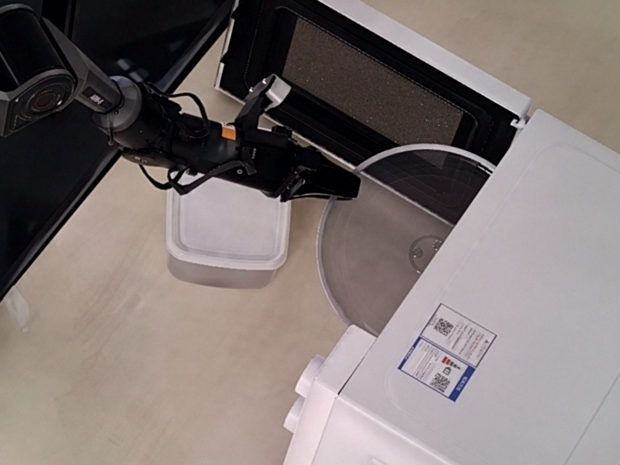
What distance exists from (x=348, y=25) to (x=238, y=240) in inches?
10.43

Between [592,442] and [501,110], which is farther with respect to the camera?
[501,110]

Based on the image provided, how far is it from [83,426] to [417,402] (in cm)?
40.8

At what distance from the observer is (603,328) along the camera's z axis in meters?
2.292

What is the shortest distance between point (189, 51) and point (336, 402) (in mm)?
651

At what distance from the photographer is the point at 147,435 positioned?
2.431 meters

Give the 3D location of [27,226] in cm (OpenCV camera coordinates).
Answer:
(-31.1, -0.6, 251.7)

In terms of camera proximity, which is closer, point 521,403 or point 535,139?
point 521,403

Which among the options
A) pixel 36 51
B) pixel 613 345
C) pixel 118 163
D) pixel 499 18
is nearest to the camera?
pixel 36 51

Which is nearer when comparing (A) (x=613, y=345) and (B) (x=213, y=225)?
(A) (x=613, y=345)

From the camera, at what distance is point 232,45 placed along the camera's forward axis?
102.15 inches

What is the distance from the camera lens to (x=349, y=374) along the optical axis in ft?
7.266

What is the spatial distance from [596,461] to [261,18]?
0.655 metres

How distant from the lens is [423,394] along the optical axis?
2216mm

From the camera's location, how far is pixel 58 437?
241.2cm

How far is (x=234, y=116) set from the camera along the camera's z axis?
2.680 meters

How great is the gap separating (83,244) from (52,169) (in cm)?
9.3

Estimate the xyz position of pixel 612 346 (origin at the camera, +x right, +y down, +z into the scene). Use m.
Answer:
(0.302, 0.114, 2.282)

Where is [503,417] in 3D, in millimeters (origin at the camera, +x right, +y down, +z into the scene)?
(188, 179, 2217)

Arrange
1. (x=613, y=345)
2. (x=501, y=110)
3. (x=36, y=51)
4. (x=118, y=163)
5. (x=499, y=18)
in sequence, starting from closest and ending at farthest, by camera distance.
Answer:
(x=36, y=51)
(x=613, y=345)
(x=501, y=110)
(x=118, y=163)
(x=499, y=18)

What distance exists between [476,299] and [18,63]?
20.53 inches

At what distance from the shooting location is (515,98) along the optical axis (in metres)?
2.435

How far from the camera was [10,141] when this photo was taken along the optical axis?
257.5 cm
